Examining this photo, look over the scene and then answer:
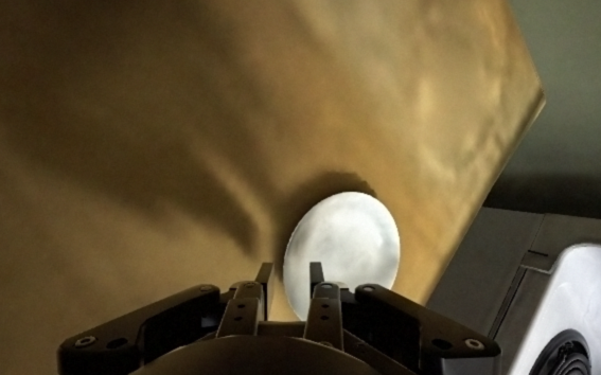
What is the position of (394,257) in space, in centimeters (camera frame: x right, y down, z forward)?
(7.7, 5.8, 23.4)

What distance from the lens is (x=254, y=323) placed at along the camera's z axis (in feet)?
0.305

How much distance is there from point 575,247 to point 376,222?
0.367m

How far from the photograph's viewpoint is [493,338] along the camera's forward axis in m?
0.399

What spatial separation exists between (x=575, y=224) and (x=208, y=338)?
0.533 meters

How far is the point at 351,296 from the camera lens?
13.4 cm

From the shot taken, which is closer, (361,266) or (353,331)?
(353,331)

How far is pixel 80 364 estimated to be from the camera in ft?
0.271

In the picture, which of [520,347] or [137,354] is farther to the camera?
[520,347]

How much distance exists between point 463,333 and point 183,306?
101 mm

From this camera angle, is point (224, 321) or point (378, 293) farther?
point (378, 293)

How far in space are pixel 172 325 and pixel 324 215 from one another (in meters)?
0.125

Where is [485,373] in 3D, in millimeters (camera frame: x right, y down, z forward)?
(52, 53, 81)

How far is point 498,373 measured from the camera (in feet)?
0.271

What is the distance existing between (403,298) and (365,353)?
0.134ft

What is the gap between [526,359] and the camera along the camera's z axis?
1.260 feet

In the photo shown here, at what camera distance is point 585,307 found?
0.451 meters

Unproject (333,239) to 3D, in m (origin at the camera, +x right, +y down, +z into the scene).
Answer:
(0.025, 0.041, 0.221)

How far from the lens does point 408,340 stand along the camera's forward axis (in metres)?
0.108

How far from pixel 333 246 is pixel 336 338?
140 millimetres

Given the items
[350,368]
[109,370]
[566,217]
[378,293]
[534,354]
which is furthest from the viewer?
[566,217]

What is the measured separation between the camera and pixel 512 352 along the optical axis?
0.372 metres

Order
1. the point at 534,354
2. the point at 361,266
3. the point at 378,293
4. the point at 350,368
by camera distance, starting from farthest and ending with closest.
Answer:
the point at 534,354
the point at 361,266
the point at 378,293
the point at 350,368
